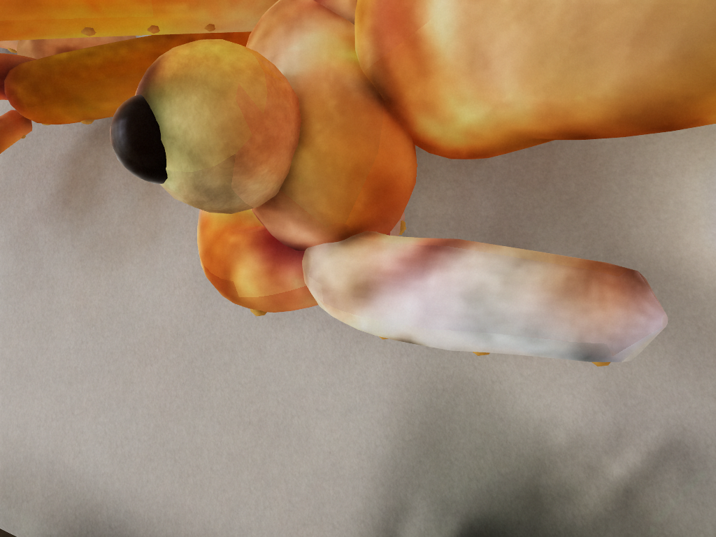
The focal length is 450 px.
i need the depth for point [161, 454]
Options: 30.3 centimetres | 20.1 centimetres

30.3 centimetres

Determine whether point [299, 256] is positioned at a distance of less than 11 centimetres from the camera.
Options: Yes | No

No

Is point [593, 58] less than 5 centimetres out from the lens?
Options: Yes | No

No

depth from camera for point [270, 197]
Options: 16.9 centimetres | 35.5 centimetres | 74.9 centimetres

16.9 centimetres

